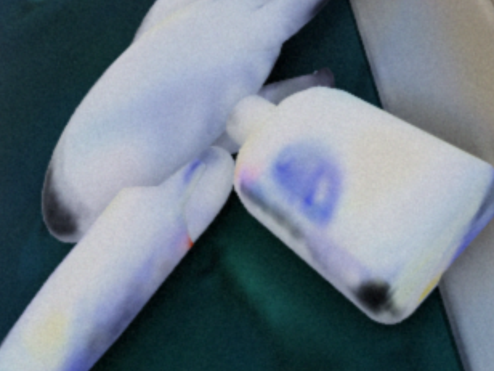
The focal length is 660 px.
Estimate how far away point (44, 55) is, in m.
0.273
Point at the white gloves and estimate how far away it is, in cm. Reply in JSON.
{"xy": [214, 15], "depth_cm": 19.4}
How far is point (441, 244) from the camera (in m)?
0.126
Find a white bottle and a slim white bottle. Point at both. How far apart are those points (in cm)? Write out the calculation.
White bottle: pixel (315, 195), depth ≈ 14.2 cm
Slim white bottle: pixel (146, 256), depth ≈ 16.1 cm
Offset in the image plane ≈ 4.1 cm
Depth offset = 16.1 - 14.2 = 1.9 cm
Total distance = √(offset in the image plane² + depth offset²) = √(4.1² + 1.9²) = 4.5 cm
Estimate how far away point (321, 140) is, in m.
0.150
